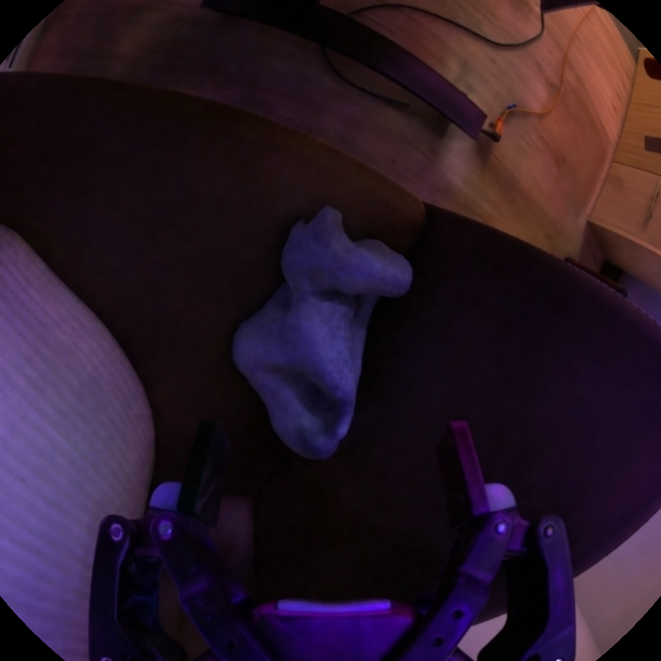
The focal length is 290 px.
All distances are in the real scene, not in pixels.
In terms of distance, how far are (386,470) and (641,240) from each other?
4.024 feet

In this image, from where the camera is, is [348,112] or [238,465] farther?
[348,112]

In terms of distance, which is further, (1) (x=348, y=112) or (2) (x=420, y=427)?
(1) (x=348, y=112)

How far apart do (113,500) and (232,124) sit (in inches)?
10.23

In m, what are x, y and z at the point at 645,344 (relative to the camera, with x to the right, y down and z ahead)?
(0.132, 0.006, 0.070)

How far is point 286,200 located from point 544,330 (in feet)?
0.595

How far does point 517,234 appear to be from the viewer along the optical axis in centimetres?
78.3

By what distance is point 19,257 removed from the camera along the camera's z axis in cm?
10.9

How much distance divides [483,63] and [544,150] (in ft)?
1.150

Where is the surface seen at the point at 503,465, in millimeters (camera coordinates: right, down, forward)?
(87, 67, 118)

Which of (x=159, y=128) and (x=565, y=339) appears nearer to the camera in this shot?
(x=565, y=339)

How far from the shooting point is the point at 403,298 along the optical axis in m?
0.241

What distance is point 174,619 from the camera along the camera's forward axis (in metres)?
0.216

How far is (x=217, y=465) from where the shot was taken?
9.4cm

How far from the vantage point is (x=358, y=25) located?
333 millimetres

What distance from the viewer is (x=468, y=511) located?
0.241 ft

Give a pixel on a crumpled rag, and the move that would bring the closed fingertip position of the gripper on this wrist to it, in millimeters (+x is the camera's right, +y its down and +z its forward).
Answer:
(323, 268), offset (-5, -67, 48)

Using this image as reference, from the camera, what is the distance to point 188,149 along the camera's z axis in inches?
6.11
